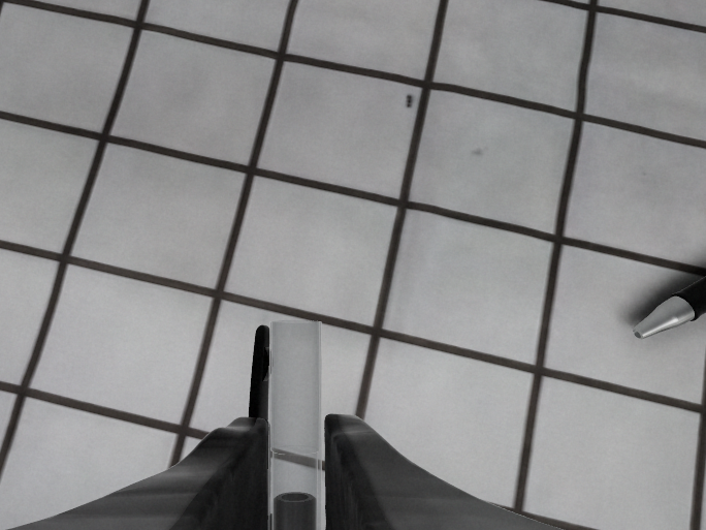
Query: Is the black pen @ (668, 313) on the gripper's right or left side?
Result: right
Query: by how far is the black pen @ (668, 313) above or below the gripper axis in the wrist cam image
Result: 2.0 cm up
Query: Determine if the end effector, advanced 2 cm along its pointing direction, would still be short of the black pen @ (668, 313). (Y/N)
Result: Y
